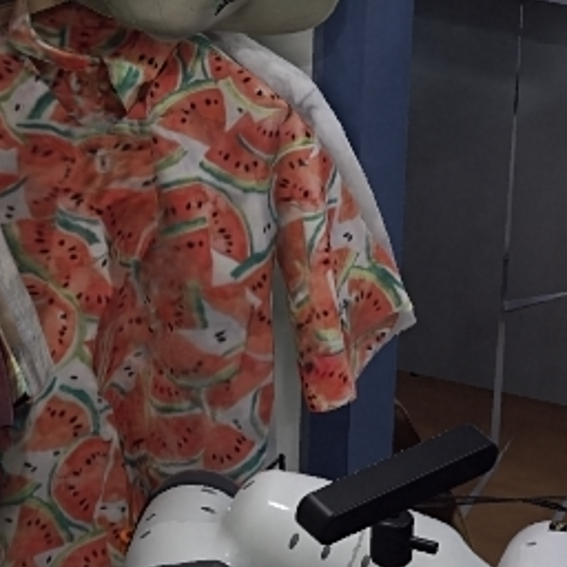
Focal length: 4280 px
**Question:** What distance separates the spot at x=233, y=14 from the spot at x=16, y=466 (metres)?
**Answer:** Around 0.50 meters.

**Question:** Camera-to-spot at x=122, y=470 range (metres)?
**Answer:** Around 4.13 meters.

**Question:** Camera-to-spot at x=322, y=552 range (metres)?
**Answer:** Around 3.72 meters.

**Question:** What's the spatial distance between the spot at x=322, y=552 and the spot at x=209, y=490 (metres)?
**Answer:** Around 0.15 meters.

**Question:** How far apart, point to point, are the spot at x=1, y=401 and the spot at x=111, y=561 (metres)?
**Answer:** Around 0.47 meters.

**Question:** Camera-to-spot at x=233, y=14 range (metres)?
**Answer:** Around 3.95 meters.

**Question:** In this image, is the spot at x=16, y=466 over 9 meters away from the camera? (Y/N)
**Answer:** N.

**Question:** Under 9 meters from the camera, the spot at x=209, y=490? (Y/N)
**Answer:** Y.

